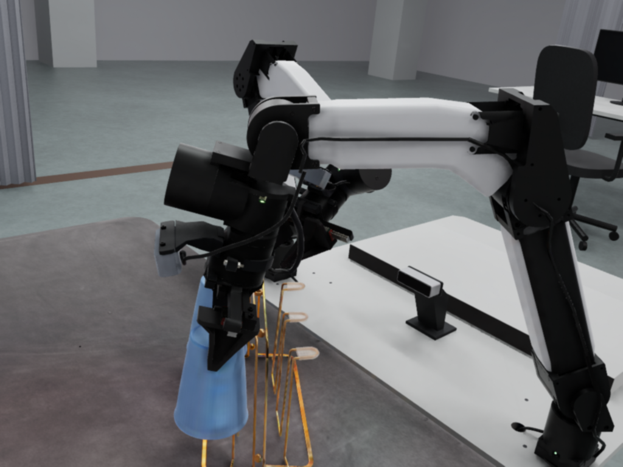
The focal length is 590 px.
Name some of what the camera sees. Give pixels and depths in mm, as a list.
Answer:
- gold wire cup rack (304, 355): 644 mm

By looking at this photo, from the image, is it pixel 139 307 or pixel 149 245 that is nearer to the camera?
pixel 139 307

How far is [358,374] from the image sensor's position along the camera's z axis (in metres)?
0.863

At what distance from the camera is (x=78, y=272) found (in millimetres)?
1077

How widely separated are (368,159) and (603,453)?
0.522m

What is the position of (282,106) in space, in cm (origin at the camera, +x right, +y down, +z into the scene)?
(-2.6, -11.2, 52.1)

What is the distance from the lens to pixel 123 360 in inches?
33.22

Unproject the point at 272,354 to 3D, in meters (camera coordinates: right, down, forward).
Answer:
(-0.059, 0.182, 0.884)

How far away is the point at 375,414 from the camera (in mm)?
785

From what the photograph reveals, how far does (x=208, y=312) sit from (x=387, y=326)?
50.0 centimetres

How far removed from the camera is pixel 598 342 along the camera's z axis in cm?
95.1

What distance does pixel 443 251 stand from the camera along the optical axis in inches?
48.99

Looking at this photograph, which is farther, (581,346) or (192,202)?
(581,346)

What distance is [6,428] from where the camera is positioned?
2.295ft

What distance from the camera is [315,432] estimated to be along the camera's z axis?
0.743 m

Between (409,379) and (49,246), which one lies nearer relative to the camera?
(409,379)

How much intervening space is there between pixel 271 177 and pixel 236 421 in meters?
0.284

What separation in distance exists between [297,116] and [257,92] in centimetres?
55.7
